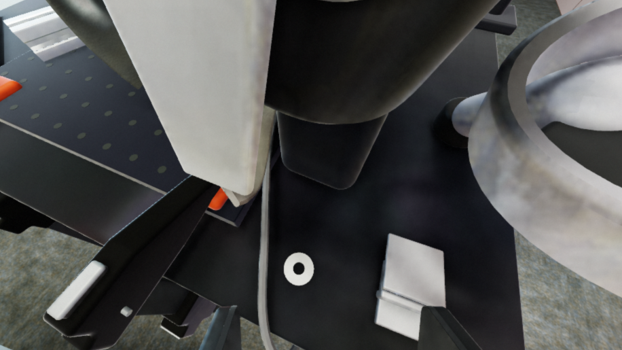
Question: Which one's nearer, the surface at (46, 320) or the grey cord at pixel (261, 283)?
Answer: the surface at (46, 320)

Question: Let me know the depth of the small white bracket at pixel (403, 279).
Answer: approximately 12.5 cm

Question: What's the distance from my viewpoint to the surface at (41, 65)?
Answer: approximately 19.6 cm

